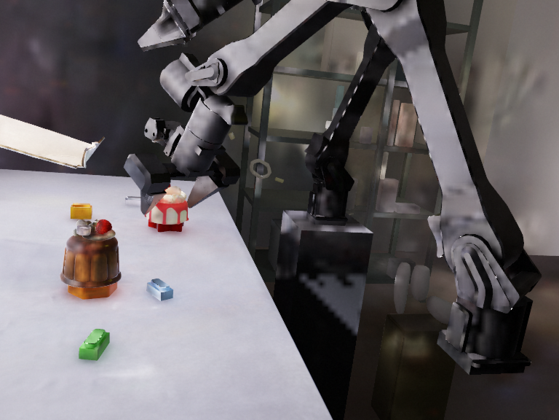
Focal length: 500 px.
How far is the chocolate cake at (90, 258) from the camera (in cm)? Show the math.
Actual size: about 7.0 cm
Edge pixels: (90, 221), (90, 288)
Apparent size = 288 - 221 = 67 px
Depth = focal length * actual size / apparent size = 500 * 7.0 / 67 = 52.2 cm
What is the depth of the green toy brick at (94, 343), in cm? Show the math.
Actual size: about 3.0 cm
Edge pixels: (84, 359), (104, 330)
Apparent size = sqrt((104 - 84)^2 + (359 - 330)^2) = 35 px
Depth = focal length * actual size / apparent size = 500 * 3.0 / 35 = 42.9 cm
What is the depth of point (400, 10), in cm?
48.5
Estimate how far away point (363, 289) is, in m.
0.96
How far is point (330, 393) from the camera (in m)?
1.00
